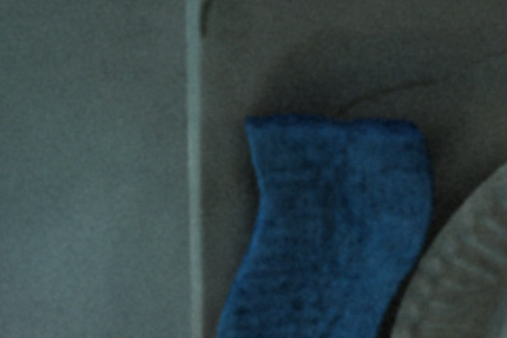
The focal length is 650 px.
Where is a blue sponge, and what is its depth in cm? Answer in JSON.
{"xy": [275, 311], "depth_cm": 23.2}
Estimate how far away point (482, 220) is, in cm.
22.8
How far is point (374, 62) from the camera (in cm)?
22.2
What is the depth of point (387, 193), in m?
0.22
